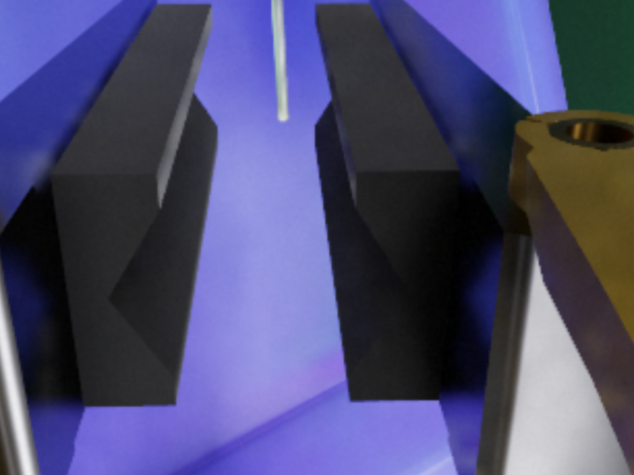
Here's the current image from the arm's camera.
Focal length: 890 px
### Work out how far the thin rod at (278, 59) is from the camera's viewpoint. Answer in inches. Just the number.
5.5

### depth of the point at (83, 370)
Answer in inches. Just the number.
2.8

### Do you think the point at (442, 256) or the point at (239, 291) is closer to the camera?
point at (442, 256)

